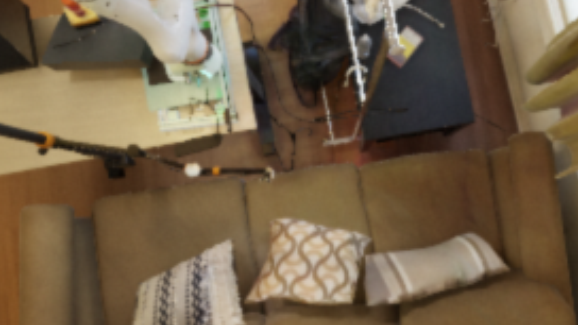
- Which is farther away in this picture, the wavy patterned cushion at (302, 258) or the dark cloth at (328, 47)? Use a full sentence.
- Of the wavy patterned cushion at (302, 258) and the dark cloth at (328, 47), the one farther from the camera is the dark cloth.
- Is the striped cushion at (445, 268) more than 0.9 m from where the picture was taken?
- Yes
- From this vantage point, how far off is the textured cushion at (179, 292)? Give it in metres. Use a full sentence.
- The camera sees the textured cushion at (179, 292) at a depth of 1.90 m.
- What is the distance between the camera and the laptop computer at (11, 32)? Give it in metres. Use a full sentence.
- Relative to the camera, the laptop computer at (11, 32) sits at a depth of 1.77 m.
